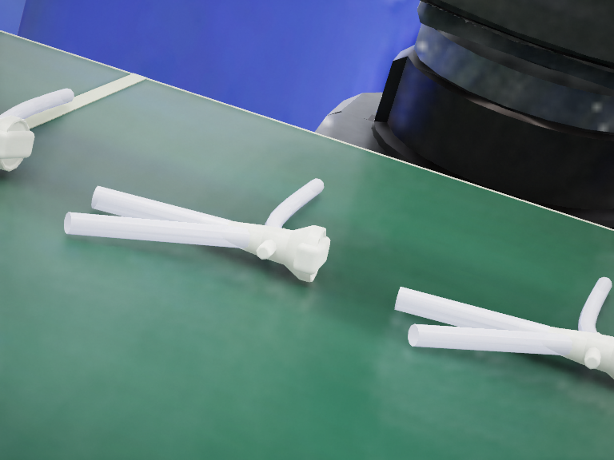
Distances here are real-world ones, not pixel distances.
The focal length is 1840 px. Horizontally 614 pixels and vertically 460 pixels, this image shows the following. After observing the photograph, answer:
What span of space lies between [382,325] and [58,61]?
193 millimetres

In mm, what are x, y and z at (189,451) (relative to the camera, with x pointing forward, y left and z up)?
(279, 18, -34)

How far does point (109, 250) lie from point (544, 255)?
0.469ft

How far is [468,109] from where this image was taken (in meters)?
0.587

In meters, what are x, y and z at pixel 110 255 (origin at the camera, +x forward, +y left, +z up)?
(0.364, 0.039, -0.005)

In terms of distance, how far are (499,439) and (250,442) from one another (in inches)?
2.17

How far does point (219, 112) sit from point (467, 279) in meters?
0.127

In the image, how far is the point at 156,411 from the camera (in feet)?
0.954

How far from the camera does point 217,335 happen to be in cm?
33.5

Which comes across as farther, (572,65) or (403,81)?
(403,81)

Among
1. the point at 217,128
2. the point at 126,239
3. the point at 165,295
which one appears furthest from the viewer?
the point at 217,128

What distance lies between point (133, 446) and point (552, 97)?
0.330 metres

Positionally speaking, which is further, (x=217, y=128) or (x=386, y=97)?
(x=386, y=97)

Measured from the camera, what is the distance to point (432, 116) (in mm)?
597

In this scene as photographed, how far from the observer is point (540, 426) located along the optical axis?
0.338m

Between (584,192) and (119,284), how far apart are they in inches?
10.92

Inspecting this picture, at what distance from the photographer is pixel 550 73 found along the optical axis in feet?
1.930

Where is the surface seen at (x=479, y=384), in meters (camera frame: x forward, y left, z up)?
(0.351, -0.033, -0.030)

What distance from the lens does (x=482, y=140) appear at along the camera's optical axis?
1.927 feet

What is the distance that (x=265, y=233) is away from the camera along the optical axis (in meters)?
0.382

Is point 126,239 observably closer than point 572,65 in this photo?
Yes

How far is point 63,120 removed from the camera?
461 millimetres

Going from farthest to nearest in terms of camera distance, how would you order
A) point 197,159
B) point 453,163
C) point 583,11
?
point 453,163 → point 583,11 → point 197,159
